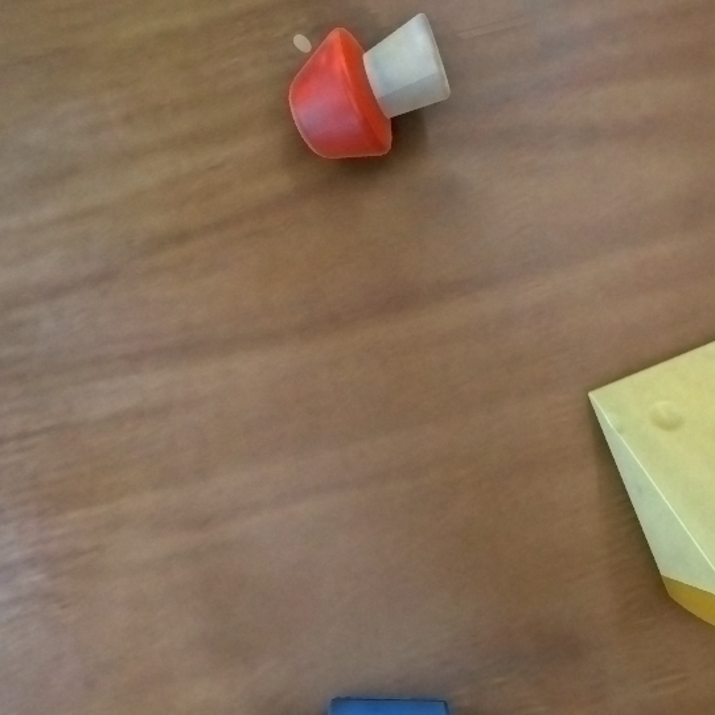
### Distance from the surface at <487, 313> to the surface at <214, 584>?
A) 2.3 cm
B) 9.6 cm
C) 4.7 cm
B) 9.6 cm

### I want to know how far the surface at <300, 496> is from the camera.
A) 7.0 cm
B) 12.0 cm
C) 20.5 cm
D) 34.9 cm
B) 12.0 cm

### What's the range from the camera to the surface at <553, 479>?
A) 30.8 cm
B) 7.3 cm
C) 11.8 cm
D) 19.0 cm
C) 11.8 cm

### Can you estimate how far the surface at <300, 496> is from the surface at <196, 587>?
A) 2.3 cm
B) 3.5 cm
B) 3.5 cm

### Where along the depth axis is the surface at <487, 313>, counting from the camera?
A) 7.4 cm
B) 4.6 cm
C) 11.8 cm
C) 11.8 cm

